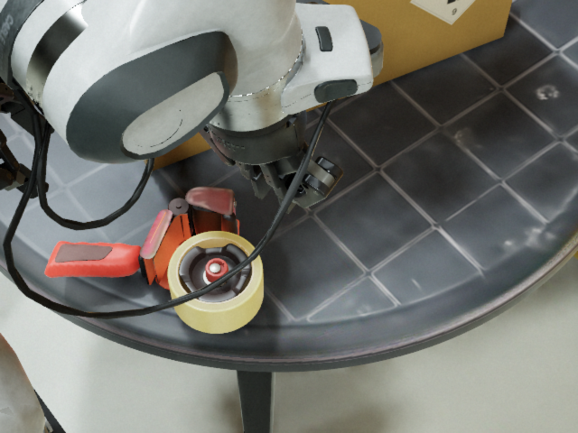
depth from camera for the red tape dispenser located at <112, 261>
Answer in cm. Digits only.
106
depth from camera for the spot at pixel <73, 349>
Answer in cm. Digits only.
181
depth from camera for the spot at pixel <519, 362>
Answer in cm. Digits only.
180
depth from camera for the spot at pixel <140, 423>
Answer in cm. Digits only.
173
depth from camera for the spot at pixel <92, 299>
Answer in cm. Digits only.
109
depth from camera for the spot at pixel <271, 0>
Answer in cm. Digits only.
59
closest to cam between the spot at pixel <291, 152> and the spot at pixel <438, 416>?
spot at pixel <291, 152>
